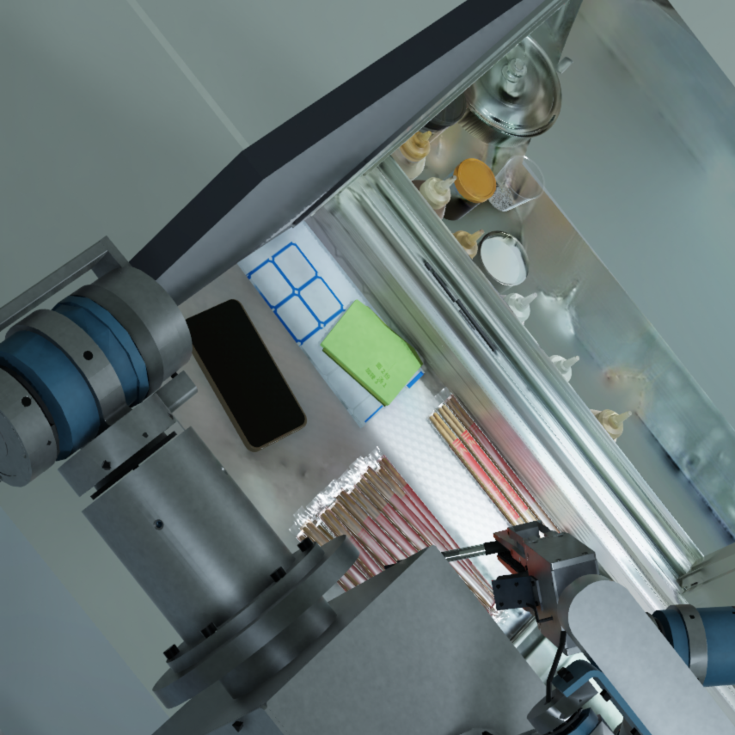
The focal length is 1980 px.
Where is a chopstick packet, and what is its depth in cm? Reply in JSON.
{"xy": [474, 445], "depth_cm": 210.8}
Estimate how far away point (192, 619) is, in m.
1.309
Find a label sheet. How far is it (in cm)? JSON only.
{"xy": [290, 259], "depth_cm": 207.6}
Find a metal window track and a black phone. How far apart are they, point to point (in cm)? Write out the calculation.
Metal window track: pixel (501, 353), depth ≈ 210.1 cm
Black phone: pixel (216, 353), depth ≈ 197.6 cm
Difference in the image plane ≈ 28.9 cm
Depth difference = 210.1 - 197.6 = 12.5 cm
Distance = sqrt(difference in the image plane^2 + depth difference^2) = sqrt(28.9^2 + 12.5^2) = 31.5 cm
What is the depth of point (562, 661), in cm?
206.3
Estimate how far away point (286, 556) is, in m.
1.334
